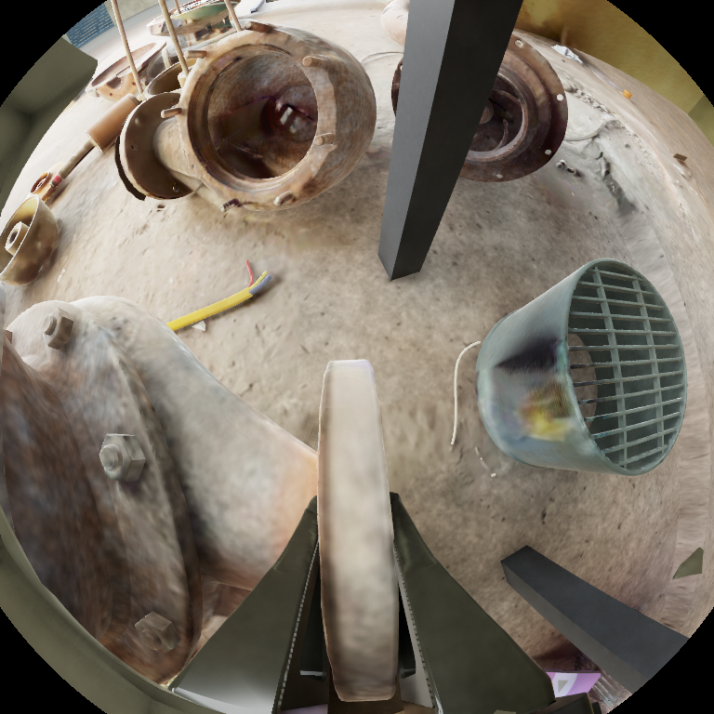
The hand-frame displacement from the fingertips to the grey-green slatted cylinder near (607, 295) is 31.2 cm right, 3.3 cm up and 20.8 cm forward.
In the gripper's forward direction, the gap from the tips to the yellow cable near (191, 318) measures 29.9 cm.
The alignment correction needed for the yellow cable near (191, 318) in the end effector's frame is 22.1 cm left and 2.9 cm down.
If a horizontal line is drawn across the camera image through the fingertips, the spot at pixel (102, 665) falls below it.
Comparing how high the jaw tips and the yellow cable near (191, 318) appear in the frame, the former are lower.
